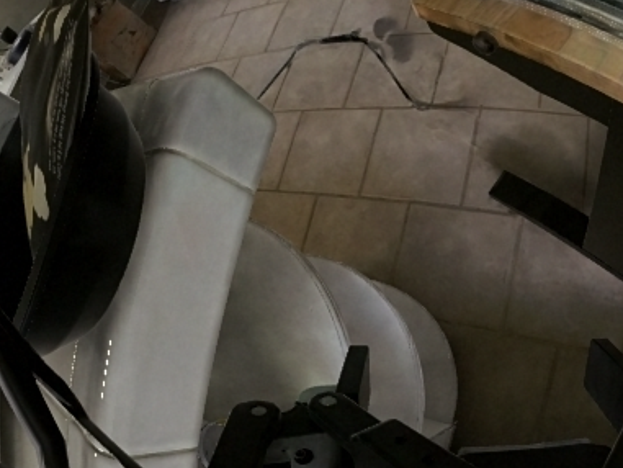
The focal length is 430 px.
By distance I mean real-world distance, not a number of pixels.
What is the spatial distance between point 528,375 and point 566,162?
546 millimetres

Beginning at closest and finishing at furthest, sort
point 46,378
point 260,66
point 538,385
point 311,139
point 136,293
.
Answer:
point 46,378, point 136,293, point 538,385, point 311,139, point 260,66

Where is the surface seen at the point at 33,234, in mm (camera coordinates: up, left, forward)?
(2, 134, 178)

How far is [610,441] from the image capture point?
0.715 m

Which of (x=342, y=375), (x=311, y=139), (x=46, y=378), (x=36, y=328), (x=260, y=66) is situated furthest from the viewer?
(x=260, y=66)

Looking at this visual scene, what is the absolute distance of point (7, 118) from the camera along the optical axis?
274 mm

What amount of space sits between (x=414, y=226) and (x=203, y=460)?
0.881m

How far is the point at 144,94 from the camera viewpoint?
0.239 meters

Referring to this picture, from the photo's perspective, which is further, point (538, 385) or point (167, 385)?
point (538, 385)

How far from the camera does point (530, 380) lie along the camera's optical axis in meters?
0.859

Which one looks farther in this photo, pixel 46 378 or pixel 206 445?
pixel 206 445

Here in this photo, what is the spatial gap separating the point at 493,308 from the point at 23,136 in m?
0.991

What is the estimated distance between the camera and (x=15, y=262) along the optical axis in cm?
25.5

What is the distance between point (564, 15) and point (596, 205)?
0.353m

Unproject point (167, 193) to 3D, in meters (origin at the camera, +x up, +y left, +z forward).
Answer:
(0.020, 0.071, 0.203)

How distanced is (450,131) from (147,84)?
1.047 m

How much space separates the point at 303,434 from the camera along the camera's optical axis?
0.104 m

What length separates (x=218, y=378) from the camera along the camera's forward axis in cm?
56.2

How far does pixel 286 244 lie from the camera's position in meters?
0.562

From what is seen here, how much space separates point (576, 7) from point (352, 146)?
3.354ft

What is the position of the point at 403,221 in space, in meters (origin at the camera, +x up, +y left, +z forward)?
(0.034, -0.247, 1.146)

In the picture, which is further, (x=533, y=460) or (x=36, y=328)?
(x=36, y=328)

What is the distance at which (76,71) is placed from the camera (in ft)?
0.462
